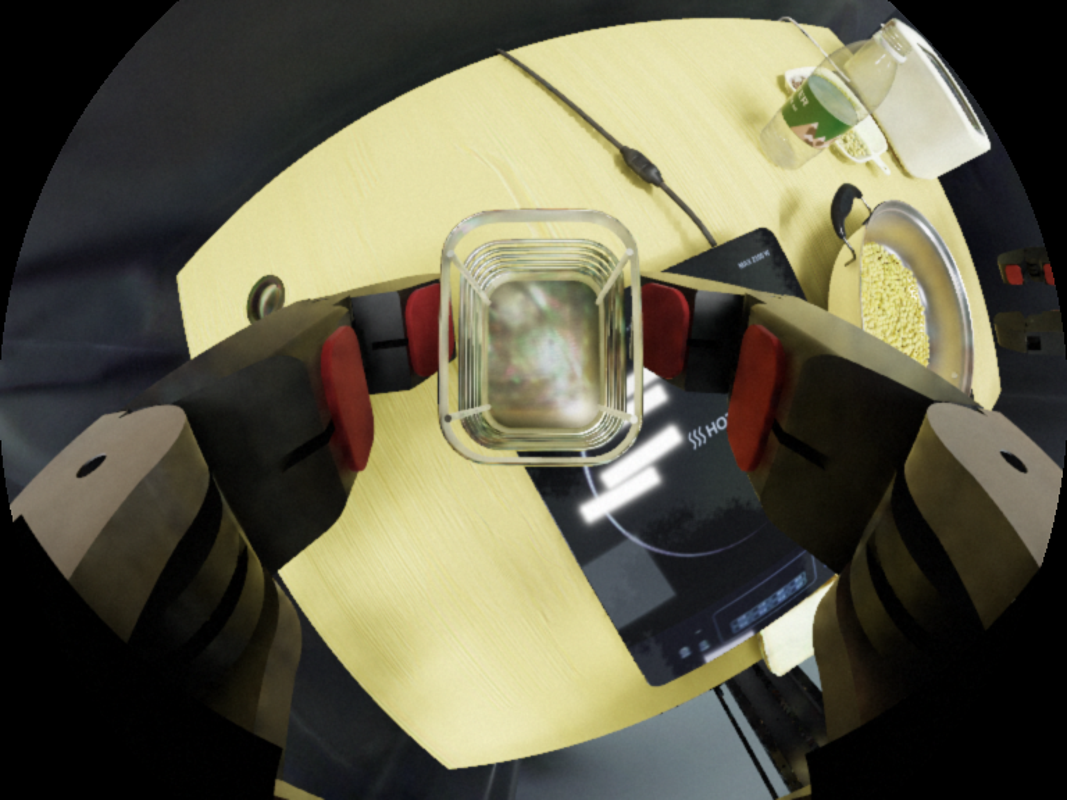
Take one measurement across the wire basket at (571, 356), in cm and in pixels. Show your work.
Real size ≈ 7.8 cm
Opposite edges: (437, 337), (643, 337)
Size in the image = 643 - 437 = 206 px
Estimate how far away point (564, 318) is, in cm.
21.9
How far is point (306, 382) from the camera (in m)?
0.062
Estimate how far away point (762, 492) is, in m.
0.071
